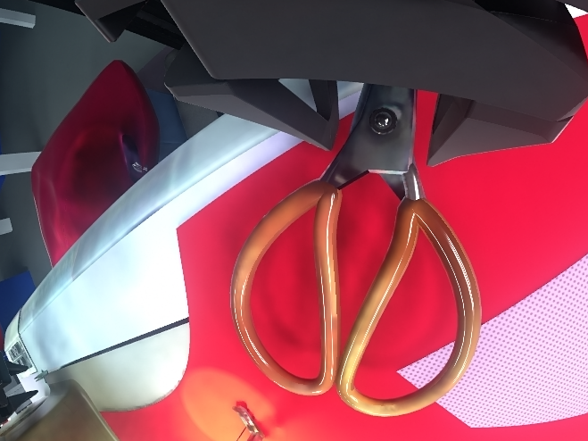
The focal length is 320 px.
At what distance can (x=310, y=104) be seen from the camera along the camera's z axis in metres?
0.176

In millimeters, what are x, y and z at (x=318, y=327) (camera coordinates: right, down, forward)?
(14, 66, 191)

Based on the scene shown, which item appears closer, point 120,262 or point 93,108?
point 120,262

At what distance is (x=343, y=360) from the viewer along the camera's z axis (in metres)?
0.138

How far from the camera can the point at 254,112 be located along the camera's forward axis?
0.259 ft

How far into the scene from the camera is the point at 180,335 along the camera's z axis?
0.240 metres

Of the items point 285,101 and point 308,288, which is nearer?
point 285,101

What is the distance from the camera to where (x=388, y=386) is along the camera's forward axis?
0.595 ft

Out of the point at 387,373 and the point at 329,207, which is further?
the point at 387,373

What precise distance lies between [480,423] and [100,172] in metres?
0.897

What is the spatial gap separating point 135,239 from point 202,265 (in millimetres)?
73

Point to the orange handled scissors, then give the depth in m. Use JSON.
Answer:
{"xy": [391, 145], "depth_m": 0.116}

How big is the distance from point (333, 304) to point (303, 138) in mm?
71

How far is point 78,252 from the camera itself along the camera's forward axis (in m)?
0.296

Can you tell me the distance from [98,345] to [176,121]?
803 millimetres

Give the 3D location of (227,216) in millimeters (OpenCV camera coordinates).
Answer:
(-42, -3, 201)

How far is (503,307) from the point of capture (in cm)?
14.9

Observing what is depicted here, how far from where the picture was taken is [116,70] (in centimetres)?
68.7
